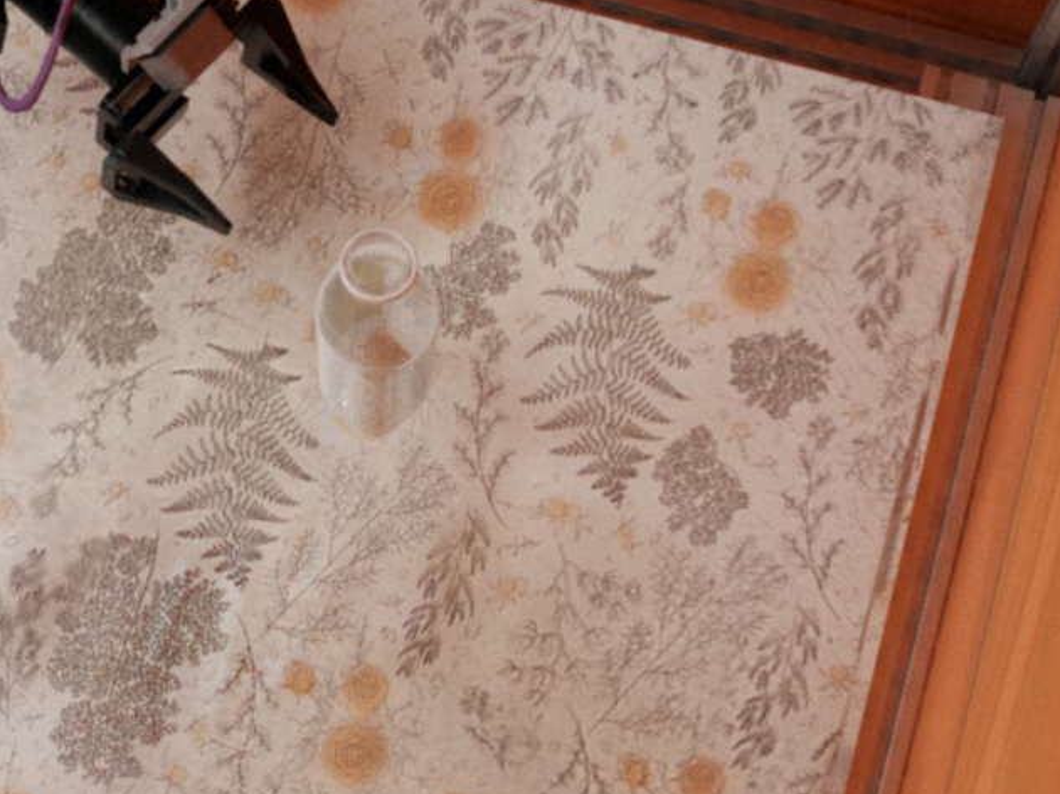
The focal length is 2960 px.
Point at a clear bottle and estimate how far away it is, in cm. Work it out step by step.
Position in the image: (362, 317)
Opposite edges: (316, 333), (438, 333)
Span in pixels = 438 - 316 = 122 px
Physical span ≈ 7.0 cm
Depth = focal length × physical span / span in pixels = 2960 × 7.0 / 122 = 169.8 cm
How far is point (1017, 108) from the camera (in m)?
1.859
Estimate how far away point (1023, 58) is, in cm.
191.1
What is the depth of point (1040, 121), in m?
1.865
